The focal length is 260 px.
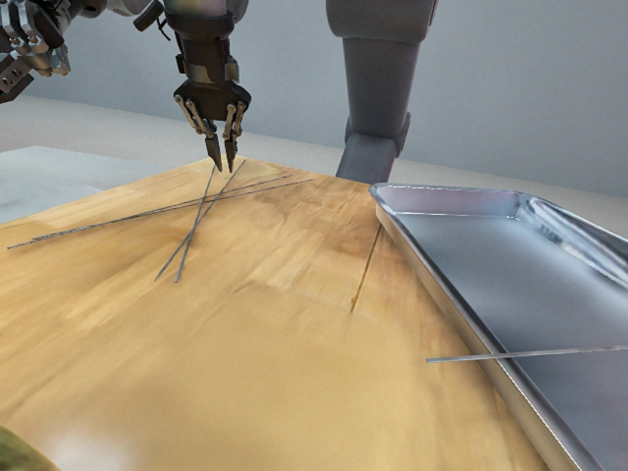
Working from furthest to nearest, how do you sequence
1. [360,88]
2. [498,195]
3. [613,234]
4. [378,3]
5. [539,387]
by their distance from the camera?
[360,88]
[378,3]
[498,195]
[613,234]
[539,387]

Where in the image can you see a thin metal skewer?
(542, 352)

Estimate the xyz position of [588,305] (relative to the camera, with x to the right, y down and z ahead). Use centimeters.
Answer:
(28.0, 7.2, 26.8)

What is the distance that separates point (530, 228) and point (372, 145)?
533 mm

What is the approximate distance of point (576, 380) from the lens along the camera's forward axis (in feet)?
0.637

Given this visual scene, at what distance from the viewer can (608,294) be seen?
0.940ft

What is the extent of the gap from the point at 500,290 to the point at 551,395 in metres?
0.110

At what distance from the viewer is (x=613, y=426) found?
169 millimetres

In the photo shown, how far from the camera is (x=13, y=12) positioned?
0.208 metres

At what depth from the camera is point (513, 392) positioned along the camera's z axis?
16.1 centimetres

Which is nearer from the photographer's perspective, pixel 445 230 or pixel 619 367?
pixel 619 367

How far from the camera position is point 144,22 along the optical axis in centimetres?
28.4

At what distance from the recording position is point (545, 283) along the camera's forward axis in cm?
29.3

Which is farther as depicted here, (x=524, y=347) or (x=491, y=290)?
(x=491, y=290)

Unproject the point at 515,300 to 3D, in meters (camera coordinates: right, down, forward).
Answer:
(0.202, 0.065, 0.263)

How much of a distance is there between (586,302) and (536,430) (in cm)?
20.4

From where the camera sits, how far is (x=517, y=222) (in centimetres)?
42.8

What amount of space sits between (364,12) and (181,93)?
37.9cm
